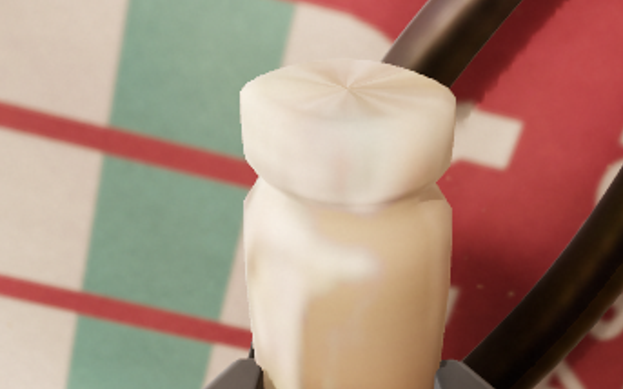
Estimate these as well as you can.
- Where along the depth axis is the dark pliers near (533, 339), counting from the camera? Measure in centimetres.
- Roughly 14.3 centimetres.
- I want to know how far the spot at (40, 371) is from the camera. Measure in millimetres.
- Roughly 161 millimetres.
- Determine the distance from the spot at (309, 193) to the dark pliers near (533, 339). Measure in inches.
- Roughly 3.1 inches.
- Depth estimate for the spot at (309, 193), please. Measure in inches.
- Roughly 2.9 inches.
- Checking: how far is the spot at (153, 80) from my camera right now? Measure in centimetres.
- Roughly 13.9 centimetres.
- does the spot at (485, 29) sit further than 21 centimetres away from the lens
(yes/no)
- No.
